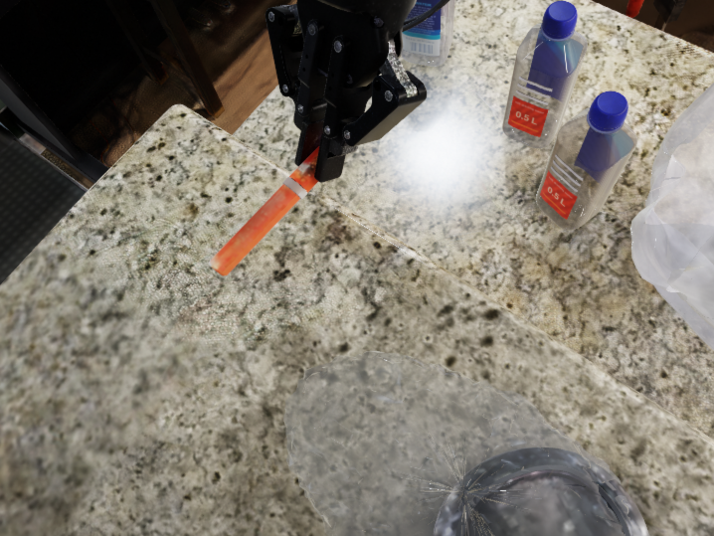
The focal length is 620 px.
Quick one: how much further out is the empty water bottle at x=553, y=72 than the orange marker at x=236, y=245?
Roughly 16.5 centimeters.
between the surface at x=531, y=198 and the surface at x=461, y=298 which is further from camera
The surface at x=531, y=198.
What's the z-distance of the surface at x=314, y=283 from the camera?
Roughly 56.8 centimeters.
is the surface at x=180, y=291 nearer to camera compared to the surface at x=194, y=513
No.
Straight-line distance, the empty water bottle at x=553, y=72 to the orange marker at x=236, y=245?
Roughly 36.9 centimeters.
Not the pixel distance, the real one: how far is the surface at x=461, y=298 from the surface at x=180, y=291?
Roughly 25.7 centimeters.
